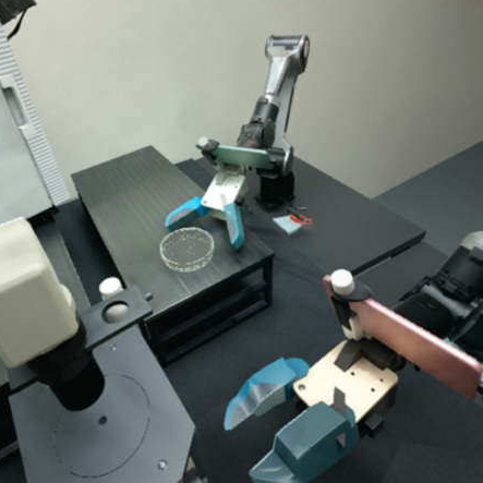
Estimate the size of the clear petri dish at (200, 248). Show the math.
True size ≈ 10.1 cm
Opposite edges: (160, 248), (213, 248)
Size in the image = 213 - 160 = 53 px
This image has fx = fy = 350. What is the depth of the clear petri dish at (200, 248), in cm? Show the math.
Depth = focal length · true size / size in the image = 350 · 10.1 / 53 = 66.7 cm
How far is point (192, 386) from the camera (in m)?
0.618
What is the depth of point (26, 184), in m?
0.708
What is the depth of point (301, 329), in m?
0.686
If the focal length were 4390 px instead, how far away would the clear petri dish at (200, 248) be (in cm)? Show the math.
Depth = focal length · true size / size in the image = 4390 · 10.1 / 53 = 836.6 cm
